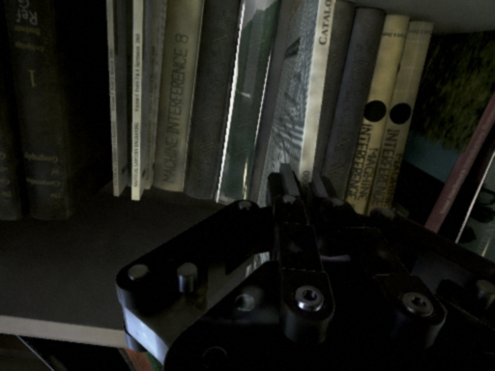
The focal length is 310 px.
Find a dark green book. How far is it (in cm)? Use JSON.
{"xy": [253, 73], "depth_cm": 34.9}
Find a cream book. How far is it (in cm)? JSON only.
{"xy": [392, 134], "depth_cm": 37.7}
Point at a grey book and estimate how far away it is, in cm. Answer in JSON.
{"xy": [343, 136], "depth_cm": 38.1}
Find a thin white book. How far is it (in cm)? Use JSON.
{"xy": [306, 71], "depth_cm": 13.7}
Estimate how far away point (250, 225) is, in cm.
11.6
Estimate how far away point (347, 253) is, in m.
0.098
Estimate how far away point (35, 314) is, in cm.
32.5
